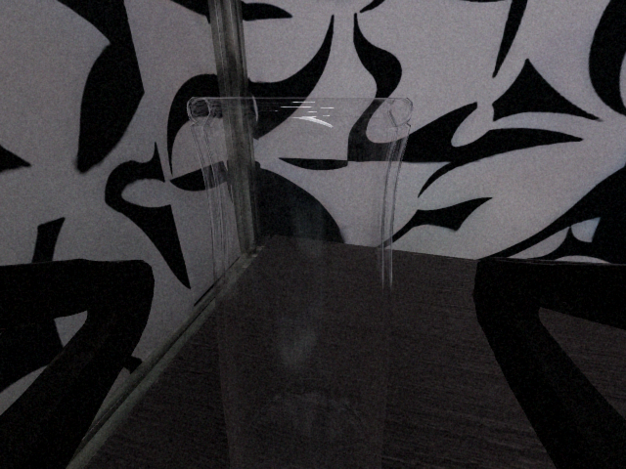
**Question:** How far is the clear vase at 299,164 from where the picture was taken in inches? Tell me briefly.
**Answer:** The camera is separated from the clear vase at 299,164 by 2.5 in.

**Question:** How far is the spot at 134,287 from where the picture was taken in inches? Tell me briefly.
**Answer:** The camera is separated from the spot at 134,287 by 2.9 in.

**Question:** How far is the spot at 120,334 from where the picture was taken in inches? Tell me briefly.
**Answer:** The camera is separated from the spot at 120,334 by 2.7 in.

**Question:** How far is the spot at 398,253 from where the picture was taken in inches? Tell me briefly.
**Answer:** The camera is separated from the spot at 398,253 by 15.7 in.

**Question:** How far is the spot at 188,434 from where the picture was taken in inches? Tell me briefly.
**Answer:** The camera is separated from the spot at 188,434 by 7.2 in.

